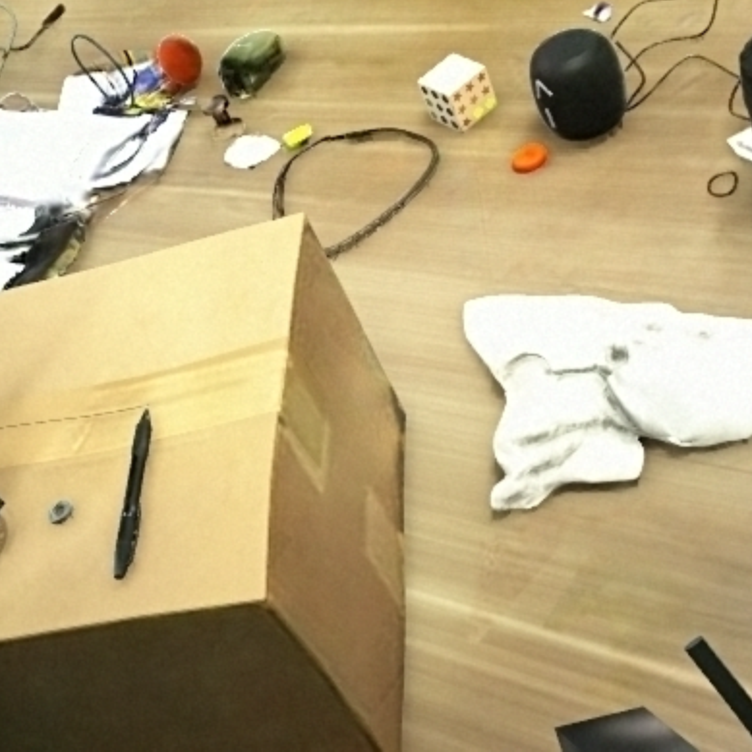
the red ball located at [184, 51] to the black speaker located at [575, 89] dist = 62 centimeters
the black speaker located at [575, 89] est. width = 9 centimeters
